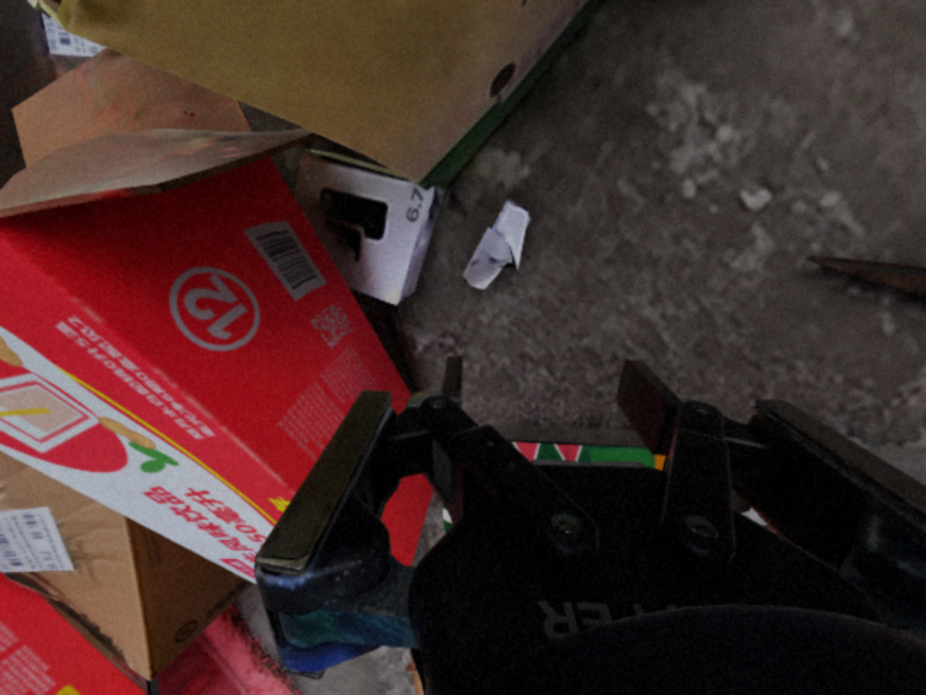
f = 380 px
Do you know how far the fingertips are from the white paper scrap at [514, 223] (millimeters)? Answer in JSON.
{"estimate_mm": 166}
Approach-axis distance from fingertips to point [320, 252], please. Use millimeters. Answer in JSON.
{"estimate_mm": 126}
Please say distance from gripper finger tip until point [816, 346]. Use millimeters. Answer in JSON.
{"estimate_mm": 269}
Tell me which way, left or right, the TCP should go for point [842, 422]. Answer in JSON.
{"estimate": "right"}
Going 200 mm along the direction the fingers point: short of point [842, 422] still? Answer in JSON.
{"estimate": false}
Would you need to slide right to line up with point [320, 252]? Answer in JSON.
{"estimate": false}
